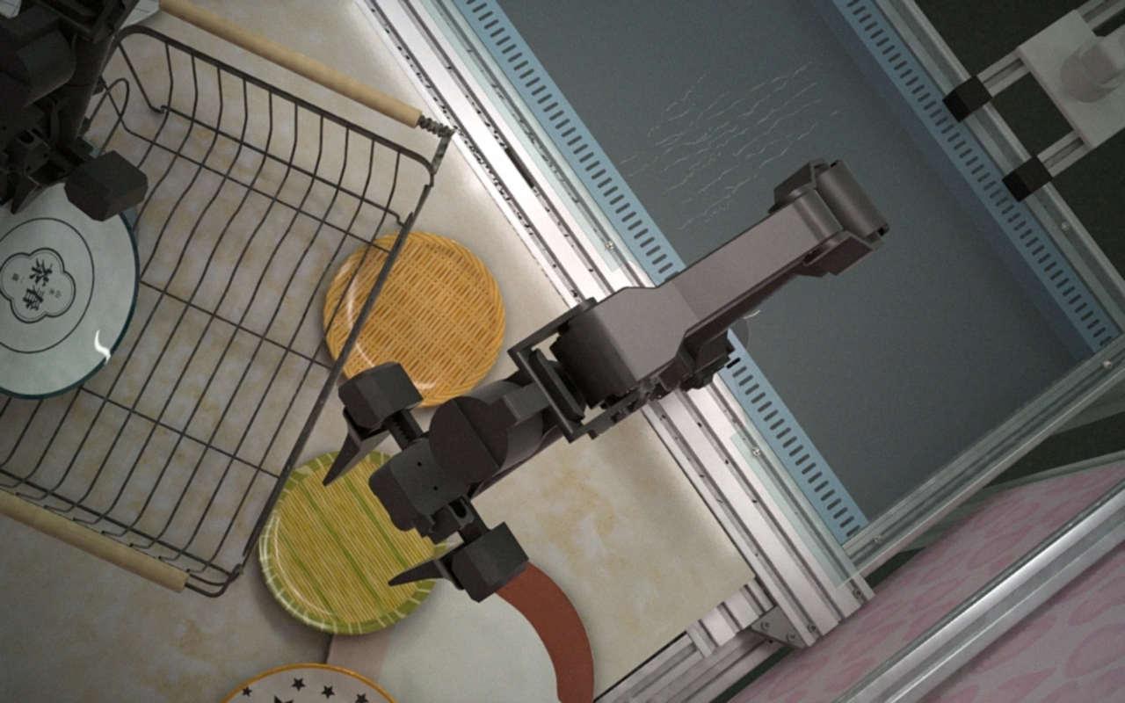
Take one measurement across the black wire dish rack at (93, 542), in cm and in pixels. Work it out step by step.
Actual size ≈ 46.3 cm
Opposite edges: (69, 544), (300, 53)
Apparent size = √((300 - 69)² + (544 - 53)²) = 543 px
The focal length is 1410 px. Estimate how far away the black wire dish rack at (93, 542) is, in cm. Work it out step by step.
Depth = focal length · actual size / apparent size = 1410 · 46.3 / 543 = 120.2 cm
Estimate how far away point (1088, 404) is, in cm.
150.9
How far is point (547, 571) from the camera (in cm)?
137.8
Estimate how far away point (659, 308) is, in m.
0.96
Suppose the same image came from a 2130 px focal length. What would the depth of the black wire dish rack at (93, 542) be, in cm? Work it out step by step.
Depth = focal length · actual size / apparent size = 2130 · 46.3 / 543 = 181.6 cm
